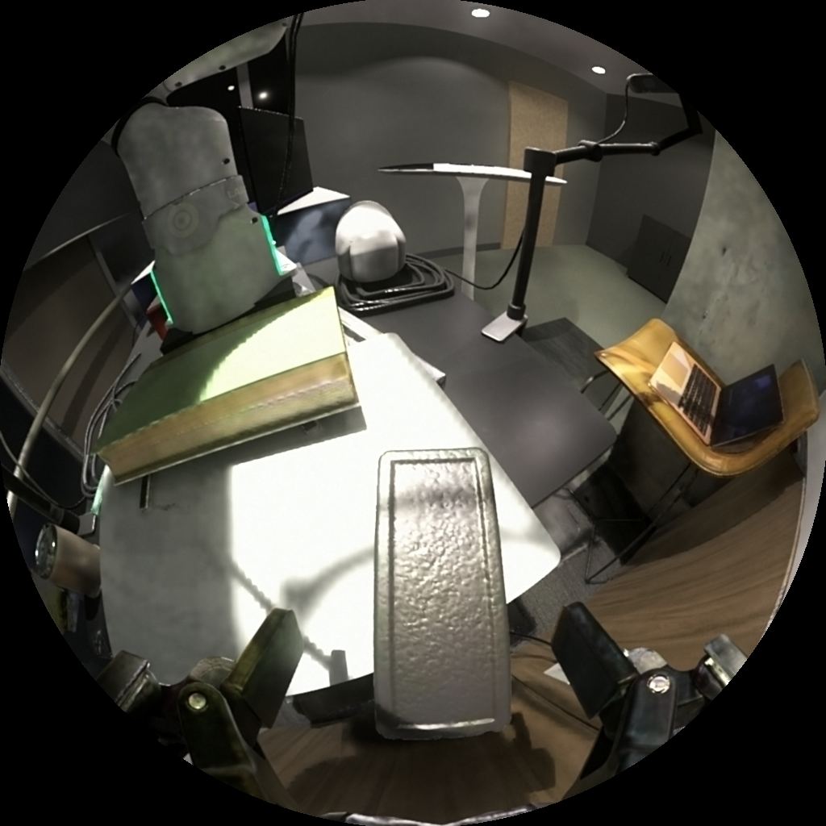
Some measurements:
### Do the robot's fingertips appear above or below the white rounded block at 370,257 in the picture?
below

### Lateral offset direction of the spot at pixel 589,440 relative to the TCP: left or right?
right

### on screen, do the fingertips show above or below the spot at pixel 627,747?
above

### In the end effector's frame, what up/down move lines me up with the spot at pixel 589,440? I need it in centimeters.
up by 3.8 cm

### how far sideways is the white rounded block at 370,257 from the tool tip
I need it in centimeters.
left by 6.2 cm

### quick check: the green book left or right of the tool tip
left

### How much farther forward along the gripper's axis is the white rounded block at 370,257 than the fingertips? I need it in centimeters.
~27.8 cm

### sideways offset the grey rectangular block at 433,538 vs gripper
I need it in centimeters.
right by 0.3 cm

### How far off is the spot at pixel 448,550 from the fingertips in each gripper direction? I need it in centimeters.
right by 0.9 cm / up by 1.6 cm / forward by 1.9 cm

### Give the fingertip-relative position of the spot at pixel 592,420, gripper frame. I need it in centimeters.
right by 16.7 cm / up by 5.5 cm / forward by 15.8 cm

